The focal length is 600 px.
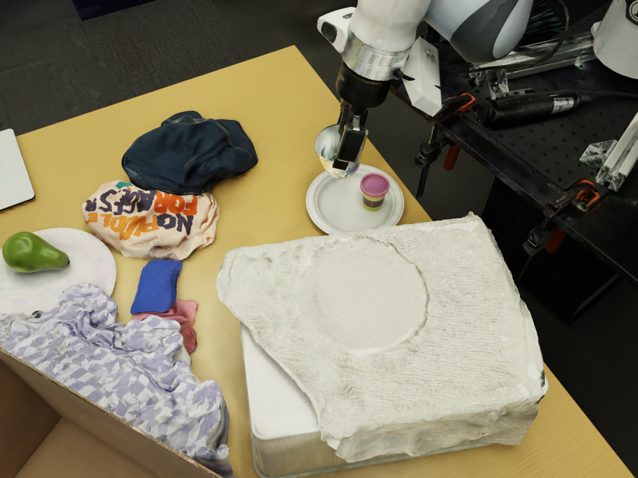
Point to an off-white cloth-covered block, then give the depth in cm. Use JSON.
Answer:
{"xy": [357, 295], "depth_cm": 80.7}

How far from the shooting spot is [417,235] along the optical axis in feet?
2.80

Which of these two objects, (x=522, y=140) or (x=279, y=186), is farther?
(x=279, y=186)

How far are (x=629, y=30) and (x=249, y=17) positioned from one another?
6.224 feet

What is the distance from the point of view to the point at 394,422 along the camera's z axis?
2.312ft

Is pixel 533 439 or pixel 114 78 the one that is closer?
pixel 533 439

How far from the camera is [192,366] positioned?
2.993 ft

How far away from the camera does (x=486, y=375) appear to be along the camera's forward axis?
0.74 m

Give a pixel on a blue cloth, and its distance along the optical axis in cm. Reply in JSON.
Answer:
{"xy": [155, 277], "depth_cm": 97.5}

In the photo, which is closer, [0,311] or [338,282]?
[338,282]

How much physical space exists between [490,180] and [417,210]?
1092mm

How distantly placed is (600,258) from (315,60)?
1744mm

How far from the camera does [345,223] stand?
1.06 metres

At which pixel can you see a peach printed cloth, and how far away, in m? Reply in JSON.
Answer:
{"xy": [189, 225], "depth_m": 1.029}

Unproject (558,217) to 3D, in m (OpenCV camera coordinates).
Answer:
(0.379, -0.034, 0.958)

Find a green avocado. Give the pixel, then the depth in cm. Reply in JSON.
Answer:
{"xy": [23, 247], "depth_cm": 95.8}

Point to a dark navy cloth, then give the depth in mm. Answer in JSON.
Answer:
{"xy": [199, 144], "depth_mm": 1060}

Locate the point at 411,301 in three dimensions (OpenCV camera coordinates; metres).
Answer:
(0.123, 0.084, 0.802)

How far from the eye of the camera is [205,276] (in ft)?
3.29

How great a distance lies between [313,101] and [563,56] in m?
0.48

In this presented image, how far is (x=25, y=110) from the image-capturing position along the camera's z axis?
2.27 meters

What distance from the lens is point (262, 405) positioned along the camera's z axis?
714 millimetres
